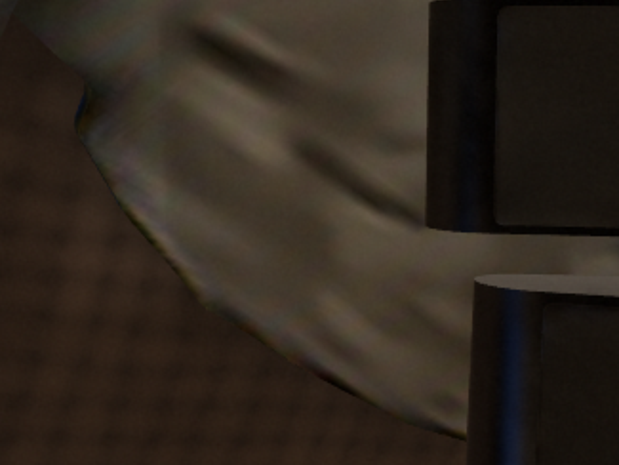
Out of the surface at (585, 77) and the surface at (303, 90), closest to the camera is the surface at (585, 77).
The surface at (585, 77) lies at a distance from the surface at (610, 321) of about 2.9 cm.
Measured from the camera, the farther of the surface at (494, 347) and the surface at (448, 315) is the surface at (448, 315).
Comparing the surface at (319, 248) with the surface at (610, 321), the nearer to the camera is the surface at (610, 321).
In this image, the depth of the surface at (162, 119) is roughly 16.3 cm.
